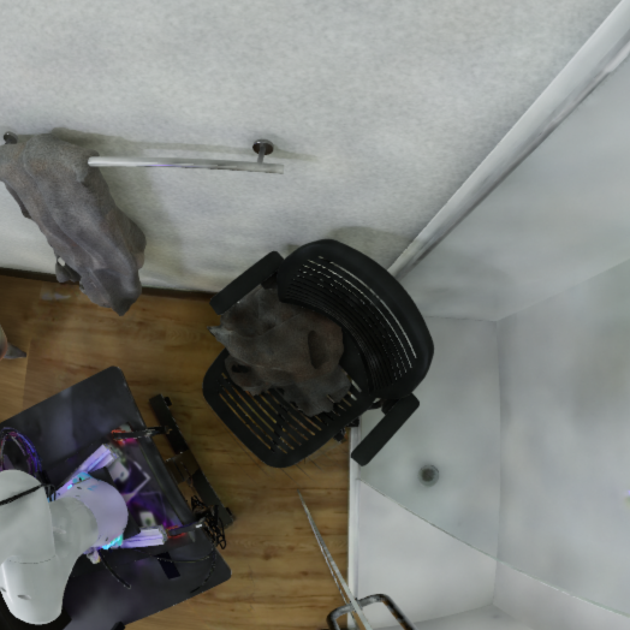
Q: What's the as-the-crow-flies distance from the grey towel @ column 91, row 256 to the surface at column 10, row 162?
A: Roughly 38.1 cm.
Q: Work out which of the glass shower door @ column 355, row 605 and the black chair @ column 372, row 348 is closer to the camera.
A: The glass shower door.
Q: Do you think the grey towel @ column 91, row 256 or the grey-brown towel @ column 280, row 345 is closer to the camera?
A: The grey towel.
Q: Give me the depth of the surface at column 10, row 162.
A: Roughly 54.2 cm.
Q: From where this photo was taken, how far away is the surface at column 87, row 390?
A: Roughly 85.1 cm.
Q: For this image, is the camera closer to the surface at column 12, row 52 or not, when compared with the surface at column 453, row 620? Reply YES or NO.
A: YES.
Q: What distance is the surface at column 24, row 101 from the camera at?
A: Roughly 50.4 cm.
